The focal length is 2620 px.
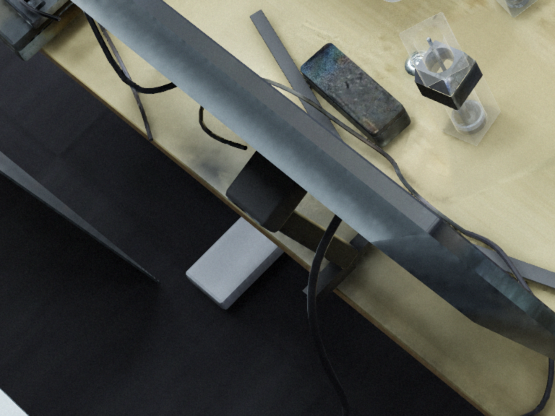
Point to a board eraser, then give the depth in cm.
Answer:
(381, 115), 262.1 cm

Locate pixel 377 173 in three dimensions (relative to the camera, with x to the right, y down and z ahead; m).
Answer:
(0.077, -0.026, 2.013)

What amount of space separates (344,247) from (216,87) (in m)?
0.41

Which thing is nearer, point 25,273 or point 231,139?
point 231,139

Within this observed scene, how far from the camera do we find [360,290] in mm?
2559

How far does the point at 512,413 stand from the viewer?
7.982 ft

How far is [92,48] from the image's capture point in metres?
2.83

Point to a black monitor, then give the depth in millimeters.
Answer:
[271, 126], 2122 millimeters

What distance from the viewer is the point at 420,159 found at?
2.62 meters

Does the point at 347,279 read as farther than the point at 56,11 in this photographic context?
No

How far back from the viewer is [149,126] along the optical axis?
9.034ft

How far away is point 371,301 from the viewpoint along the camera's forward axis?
2.55m

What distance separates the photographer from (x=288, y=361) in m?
3.50

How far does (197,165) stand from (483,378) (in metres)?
0.42

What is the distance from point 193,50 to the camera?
2147mm

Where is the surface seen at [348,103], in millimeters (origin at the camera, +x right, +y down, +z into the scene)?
(72, -105, 2643)

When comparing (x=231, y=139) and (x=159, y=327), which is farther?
(x=159, y=327)

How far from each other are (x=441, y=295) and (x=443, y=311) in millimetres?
290

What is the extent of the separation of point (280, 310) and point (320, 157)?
4.875 feet
